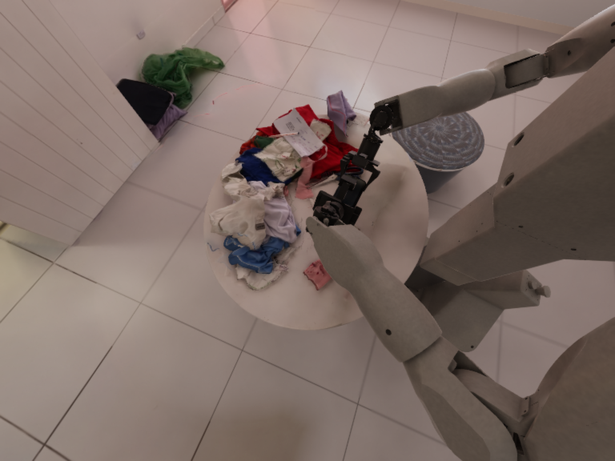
1. Could you estimate how far the red cloth located at (335, 151) is from the camera?
0.965 m
2. Given the dark blue cloth located at (260, 173) and pixel (609, 363), return the one farther from the camera.
the dark blue cloth located at (260, 173)
3. Depth estimate for pixel (114, 190), please.
1.636 m
4. How far away from the viewer does the white paper sheet located at (283, 123) sit?
0.958 m
5. From the camera's point of view, is pixel (540, 418) more than 0.15 m away?
yes
6. Does pixel (542, 315) lie farther from the camera than pixel (577, 134)?
yes
7. How far off is pixel (127, 254) from whoever took this picture?
1.472 m
8. Determine the distance from the white paper sheet located at (283, 123) to pixel (86, 330).
1.552 m
